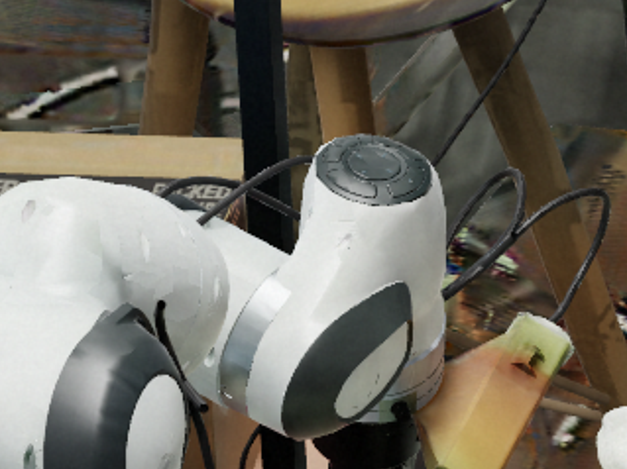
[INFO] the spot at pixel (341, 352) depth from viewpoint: 2.93 m
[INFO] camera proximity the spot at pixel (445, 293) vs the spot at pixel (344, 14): the spot at pixel (445, 293)
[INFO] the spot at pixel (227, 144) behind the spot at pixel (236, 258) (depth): 0.93 m
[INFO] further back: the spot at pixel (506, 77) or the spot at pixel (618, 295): the spot at pixel (618, 295)
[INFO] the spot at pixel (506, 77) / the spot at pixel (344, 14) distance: 0.19 m
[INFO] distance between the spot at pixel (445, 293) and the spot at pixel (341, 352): 0.20 m
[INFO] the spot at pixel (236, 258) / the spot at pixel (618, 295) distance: 2.17 m
